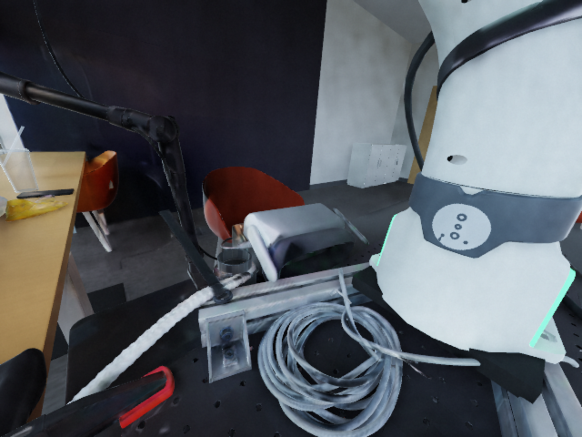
<question>Find the distance between the grey cable coil at (371, 417) and the camera.</question>
<answer>roughly 17.3 centimetres</answer>
<question>Find the distance between the yellow wrapper at (17, 210) and the camera.</question>
<answer>roughly 64.7 centimetres</answer>
<question>Find the distance between the chair at (102, 169) and the camera.</question>
<answer>roughly 154.9 centimetres</answer>
<question>Find the distance between the clear cup at (17, 162) and the camera.</question>
<answer>roughly 81.4 centimetres</answer>
<question>Find the distance between the black phone at (58, 191) and the camera.</question>
<answer>roughly 86.4 centimetres</answer>
<question>Find the distance between the spot at pixel (546, 118) and the camera.</question>
<answer>roughly 13.6 centimetres</answer>
<question>Find the depth of the spot at pixel (76, 369).</question>
<answer>roughly 21.6 centimetres</answer>
